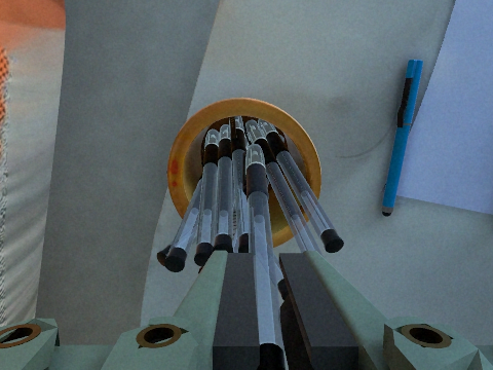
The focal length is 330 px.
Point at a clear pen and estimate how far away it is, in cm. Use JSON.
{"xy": [273, 169], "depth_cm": 21.5}
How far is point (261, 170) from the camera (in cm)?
17.8
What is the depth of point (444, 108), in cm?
30.1
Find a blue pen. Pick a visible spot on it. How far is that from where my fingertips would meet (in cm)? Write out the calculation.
Where the fingertips would meet: pixel (265, 289), depth ≈ 10.0 cm
Blue pen: pixel (395, 164), depth ≈ 30.6 cm
Ahead = object depth - fingertip depth = 30.6 - 10.0 = 20.6 cm
Right of the fingertips ≈ 13.5 cm
Down from the fingertips ≈ -5.0 cm
Straight-line distance = √(ahead² + right² + down²) = √(20.6² + 13.5² + (-5.0)²) = 25.1 cm
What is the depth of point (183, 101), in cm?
74.7
